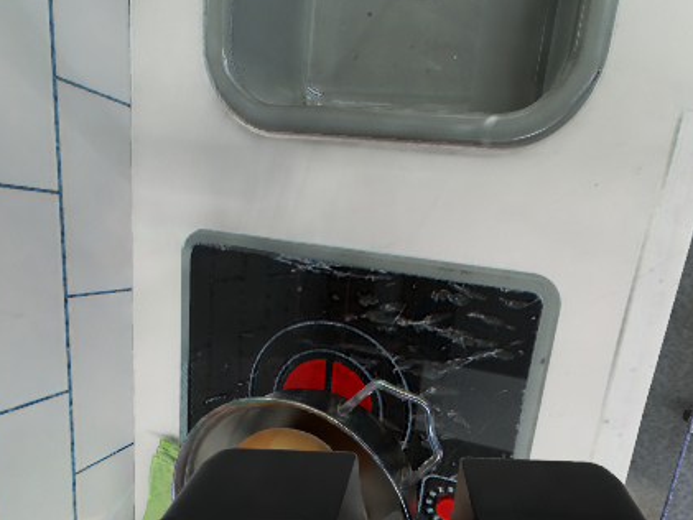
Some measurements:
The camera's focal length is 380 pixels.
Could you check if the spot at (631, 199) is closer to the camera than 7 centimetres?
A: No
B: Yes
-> A
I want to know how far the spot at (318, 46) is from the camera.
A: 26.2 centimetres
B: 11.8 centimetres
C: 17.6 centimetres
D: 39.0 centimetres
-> A
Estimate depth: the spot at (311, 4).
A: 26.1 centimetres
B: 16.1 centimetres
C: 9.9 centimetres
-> A
